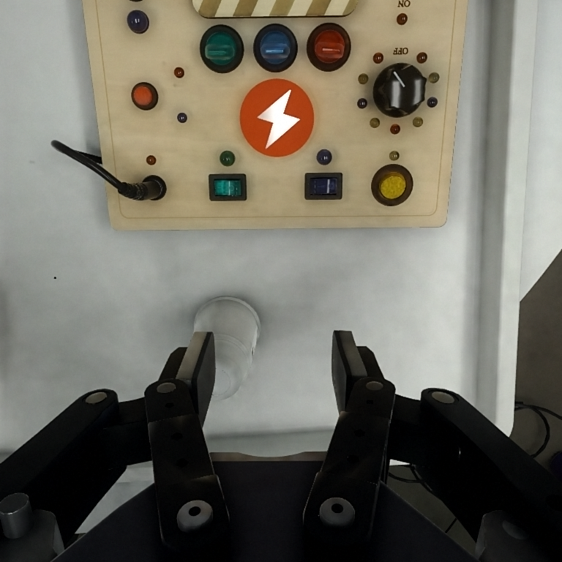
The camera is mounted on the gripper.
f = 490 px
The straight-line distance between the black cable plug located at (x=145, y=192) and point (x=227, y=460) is seven inches.
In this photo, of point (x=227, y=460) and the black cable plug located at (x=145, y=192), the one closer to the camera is point (x=227, y=460).
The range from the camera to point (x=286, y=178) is eleven inches.
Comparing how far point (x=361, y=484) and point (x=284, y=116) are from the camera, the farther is point (x=284, y=116).
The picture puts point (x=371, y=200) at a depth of eleven inches.
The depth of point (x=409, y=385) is fourteen inches.
